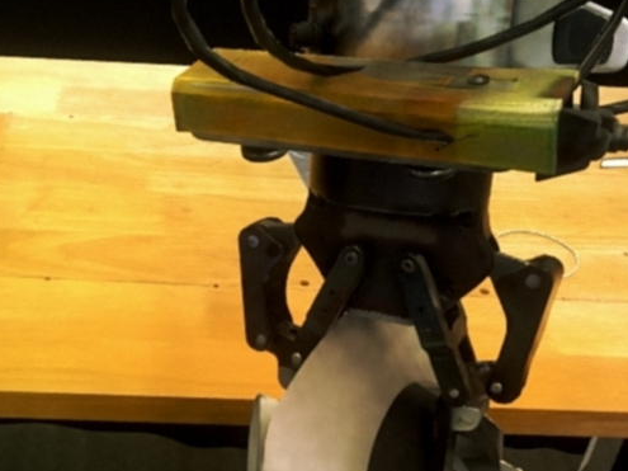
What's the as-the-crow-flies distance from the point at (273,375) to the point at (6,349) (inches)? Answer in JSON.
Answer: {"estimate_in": 8.2}
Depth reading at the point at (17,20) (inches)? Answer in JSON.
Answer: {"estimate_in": 57.8}
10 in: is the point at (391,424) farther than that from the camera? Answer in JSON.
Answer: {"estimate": true}
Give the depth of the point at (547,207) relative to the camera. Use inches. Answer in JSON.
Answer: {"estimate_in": 42.1}
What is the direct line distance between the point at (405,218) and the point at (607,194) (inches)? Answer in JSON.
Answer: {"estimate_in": 28.1}
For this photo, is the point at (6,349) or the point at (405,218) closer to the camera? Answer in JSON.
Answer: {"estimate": "point at (405,218)"}
